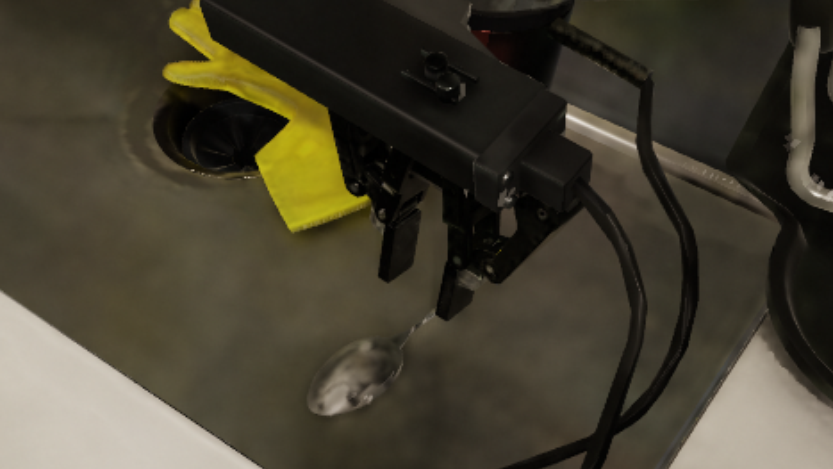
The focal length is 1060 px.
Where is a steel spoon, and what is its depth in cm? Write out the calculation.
Location: (375, 357)
Edge pixels: (357, 340), (392, 381)
Apparent size = sqrt((392 - 357)^2 + (381 - 340)^2) = 54 px
Real size ≈ 3.0 cm
Depth = focal length * real size / apparent size = 1060 * 3.0 / 54 = 58.9 cm
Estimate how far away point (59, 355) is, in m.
0.273
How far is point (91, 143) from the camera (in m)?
0.664
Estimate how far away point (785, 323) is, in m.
0.254
